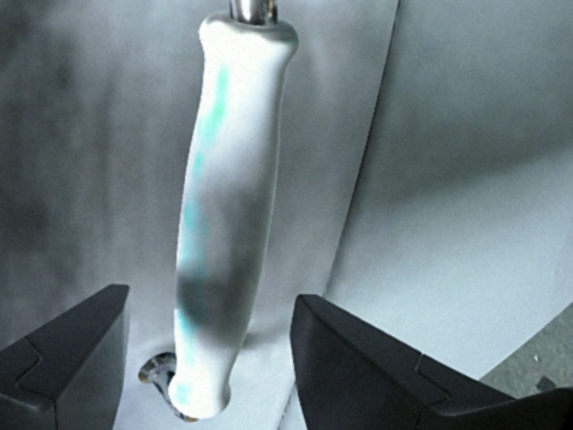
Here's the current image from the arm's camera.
At what distance from the camera does the surface at <101, 162> appear?
11.2 centimetres

Which has the lower depth value, the surface at <418, 388> or the surface at <463, 160>?
the surface at <418, 388>

How far does the camera sit from the surface at <332, 296>?
20.9 centimetres

Let me check the distance from the surface at <347, 268> to the surface at <101, 162>.
11.6 centimetres

Estimate, in the real 3D scene, the distance from the surface at <332, 296> to the surface at <463, 160>.
7.6 centimetres

